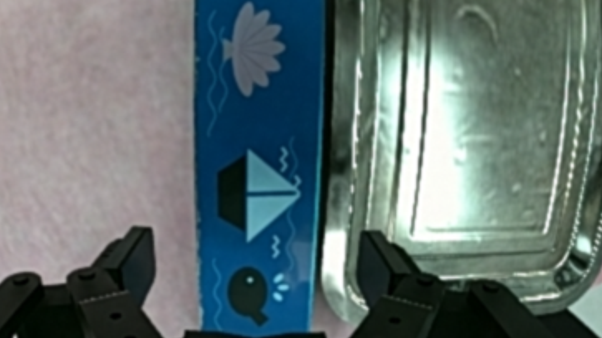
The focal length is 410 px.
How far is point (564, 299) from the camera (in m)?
0.204
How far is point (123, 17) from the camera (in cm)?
18.3
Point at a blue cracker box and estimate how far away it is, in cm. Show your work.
Pixel: (237, 264)
Endpoints: (194, 149), (321, 149)
Span in the image = 321 - 194 = 127 px
Real span ~ 4.6 cm
Distance from the camera = focal length * real span / span in the image = 410 * 4.6 / 127 = 14.9 cm
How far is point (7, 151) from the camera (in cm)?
20.0
